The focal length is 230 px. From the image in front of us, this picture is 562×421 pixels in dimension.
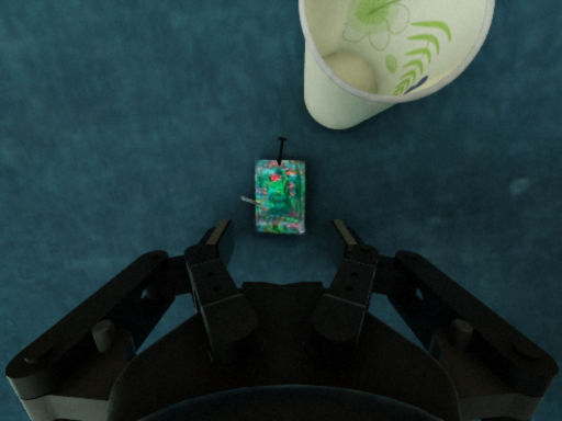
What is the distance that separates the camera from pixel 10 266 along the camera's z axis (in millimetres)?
174

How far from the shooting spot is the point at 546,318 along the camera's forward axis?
0.182 m

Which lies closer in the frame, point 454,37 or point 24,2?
point 454,37

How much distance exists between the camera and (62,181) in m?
0.169

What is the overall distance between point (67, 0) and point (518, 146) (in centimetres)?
33.8

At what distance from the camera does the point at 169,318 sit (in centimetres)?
17.8

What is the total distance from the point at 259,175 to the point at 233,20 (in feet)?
0.367

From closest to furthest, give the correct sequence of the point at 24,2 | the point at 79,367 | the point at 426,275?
the point at 79,367, the point at 426,275, the point at 24,2

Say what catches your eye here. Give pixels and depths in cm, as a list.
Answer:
- green rectangular block (281,206): 15.8 cm

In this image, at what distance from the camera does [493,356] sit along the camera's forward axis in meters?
0.062

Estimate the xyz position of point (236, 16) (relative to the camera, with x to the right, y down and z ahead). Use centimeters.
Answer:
(-3.1, -13.5, 16.1)

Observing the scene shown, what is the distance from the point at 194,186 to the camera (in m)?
0.170

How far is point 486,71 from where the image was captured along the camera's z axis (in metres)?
0.166

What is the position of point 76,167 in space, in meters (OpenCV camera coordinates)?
(-0.149, -0.032, 0.168)

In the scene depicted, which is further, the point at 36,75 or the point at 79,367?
the point at 36,75

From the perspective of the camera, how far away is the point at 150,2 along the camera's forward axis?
0.160 m

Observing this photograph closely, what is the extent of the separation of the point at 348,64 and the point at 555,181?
0.587ft

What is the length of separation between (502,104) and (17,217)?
0.366 m
